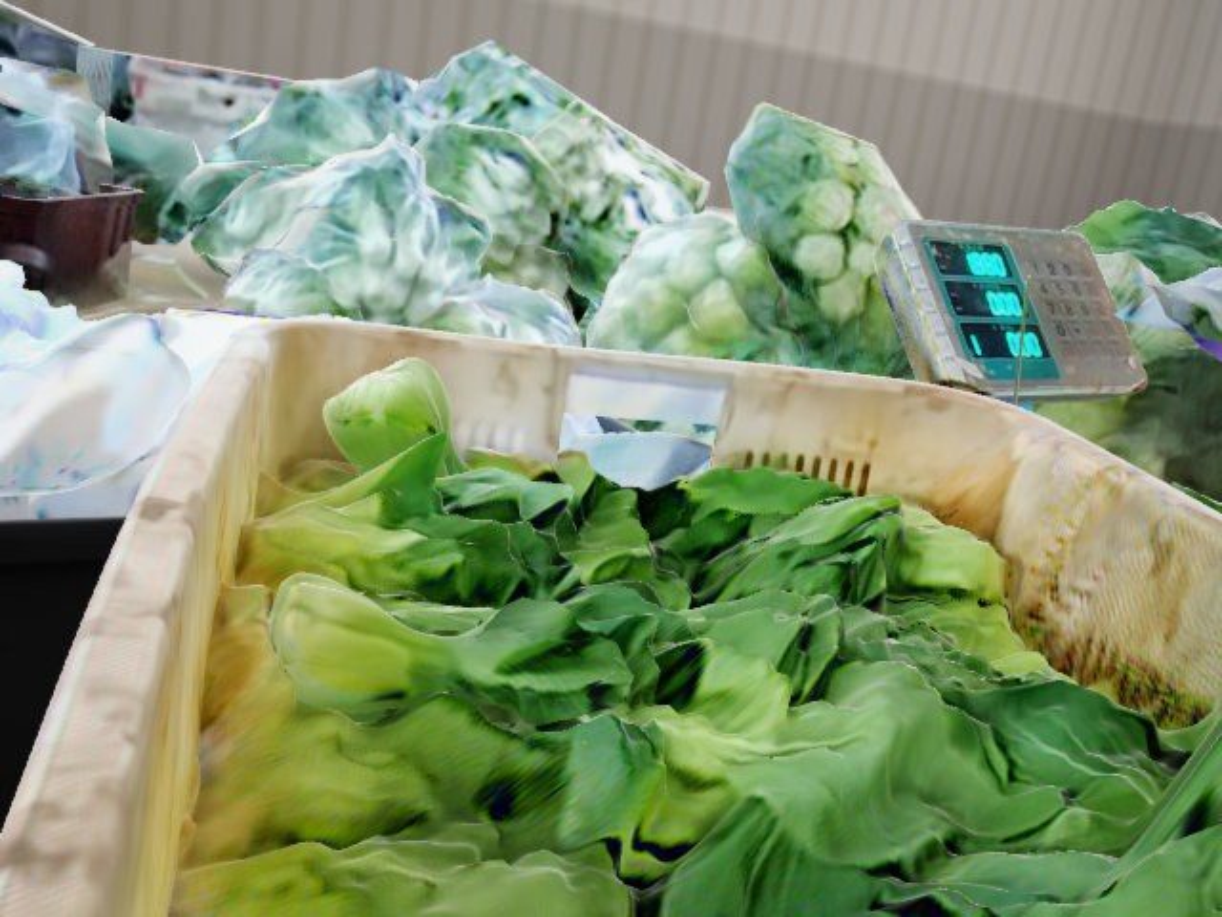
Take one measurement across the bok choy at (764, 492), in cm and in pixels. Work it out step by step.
Real size ≈ 9.1 cm
Edge pixels: (685, 499), (841, 487)
Apparent size = √((841 - 685)² + (499 - 487)²) = 156 px
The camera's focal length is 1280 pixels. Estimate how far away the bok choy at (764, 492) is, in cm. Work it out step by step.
Distance = focal length × real size / apparent size = 1280 × 9.1 / 156 = 74.7 cm
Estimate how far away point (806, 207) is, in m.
1.56
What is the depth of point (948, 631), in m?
0.68
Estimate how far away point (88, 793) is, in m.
0.24
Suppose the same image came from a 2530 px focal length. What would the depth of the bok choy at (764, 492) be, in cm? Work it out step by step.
Distance = focal length × real size / apparent size = 2530 × 9.1 / 156 = 147.6 cm
